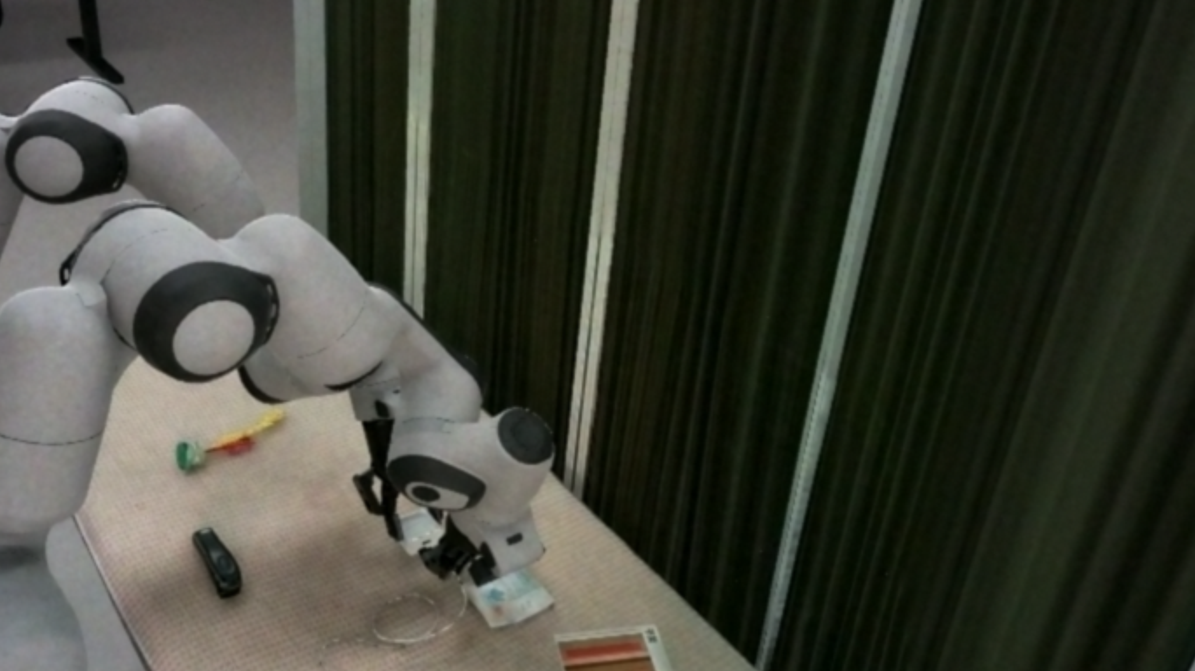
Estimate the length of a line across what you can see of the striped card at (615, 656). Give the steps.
Physical size ≈ 13.9 cm
Edge pixels: (561, 663), (665, 650)
Size in the image = √((665 - 561)² + (663 - 650)²) = 105 px
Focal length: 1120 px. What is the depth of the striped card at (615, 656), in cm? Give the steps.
Distance = focal length · physical size / size in the image = 1120 · 13.9 / 105 = 148.3 cm
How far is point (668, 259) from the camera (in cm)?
157.7
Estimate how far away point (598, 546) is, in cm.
162.3
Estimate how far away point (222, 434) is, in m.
1.770
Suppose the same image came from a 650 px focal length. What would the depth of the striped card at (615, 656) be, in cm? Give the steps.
Distance = focal length · physical size / size in the image = 650 · 13.9 / 105 = 86.0 cm
